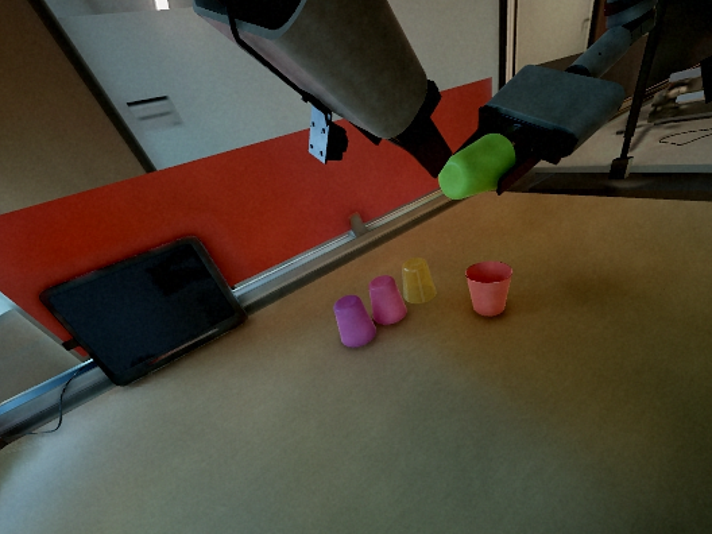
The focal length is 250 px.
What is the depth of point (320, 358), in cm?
49.3
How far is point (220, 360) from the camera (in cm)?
56.7
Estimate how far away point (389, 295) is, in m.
0.495
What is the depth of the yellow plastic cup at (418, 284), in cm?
53.3
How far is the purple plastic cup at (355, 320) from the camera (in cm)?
49.0
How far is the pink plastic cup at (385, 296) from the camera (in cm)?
50.5
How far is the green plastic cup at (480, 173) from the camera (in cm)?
34.7
